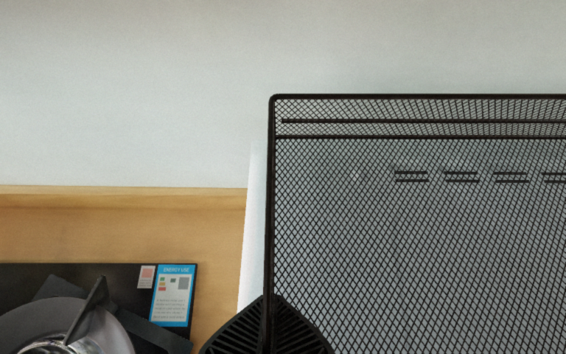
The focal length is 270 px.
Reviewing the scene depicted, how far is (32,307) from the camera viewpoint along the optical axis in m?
0.332

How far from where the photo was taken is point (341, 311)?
15.9 cm

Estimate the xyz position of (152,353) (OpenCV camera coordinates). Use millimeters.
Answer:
(-169, 228, 354)

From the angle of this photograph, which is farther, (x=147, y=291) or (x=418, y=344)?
(x=147, y=291)

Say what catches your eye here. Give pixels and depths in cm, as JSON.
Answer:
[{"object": "stove fixture", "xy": [97, 307], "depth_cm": 33.1}, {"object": "black gas stove", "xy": [18, 281], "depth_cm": 38.4}]

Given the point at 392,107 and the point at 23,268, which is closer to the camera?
the point at 392,107

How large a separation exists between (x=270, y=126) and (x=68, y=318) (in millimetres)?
372

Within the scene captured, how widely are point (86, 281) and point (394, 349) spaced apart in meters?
0.415

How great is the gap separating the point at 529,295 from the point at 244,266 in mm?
176

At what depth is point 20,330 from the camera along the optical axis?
0.330 m

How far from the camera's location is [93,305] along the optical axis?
0.328 metres

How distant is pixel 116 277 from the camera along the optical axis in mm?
388

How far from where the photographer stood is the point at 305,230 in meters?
0.178

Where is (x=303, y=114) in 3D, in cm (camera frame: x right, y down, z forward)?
(1.3, -4.1, 18.1)

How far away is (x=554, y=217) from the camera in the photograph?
182 millimetres

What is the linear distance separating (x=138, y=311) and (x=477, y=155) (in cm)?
43.0

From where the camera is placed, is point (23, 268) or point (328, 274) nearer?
point (328, 274)

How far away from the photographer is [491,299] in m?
0.162
